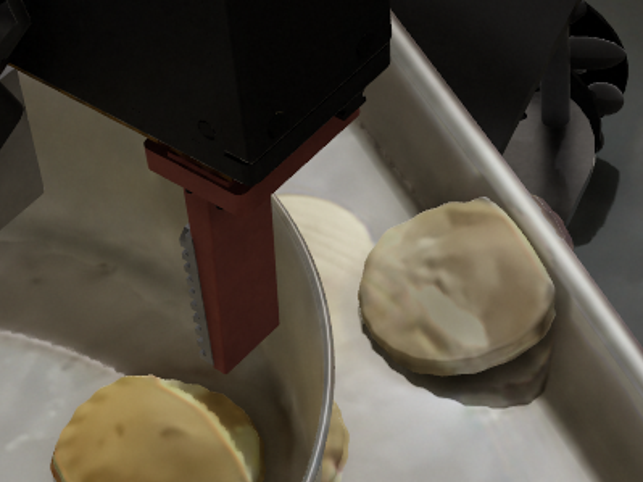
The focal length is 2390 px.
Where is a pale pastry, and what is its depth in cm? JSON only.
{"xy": [481, 268], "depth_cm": 63.1}
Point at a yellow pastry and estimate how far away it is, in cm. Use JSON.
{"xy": [100, 457], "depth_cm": 60.3}
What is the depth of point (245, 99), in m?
0.43
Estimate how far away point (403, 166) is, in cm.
68.3
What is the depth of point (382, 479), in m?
0.61
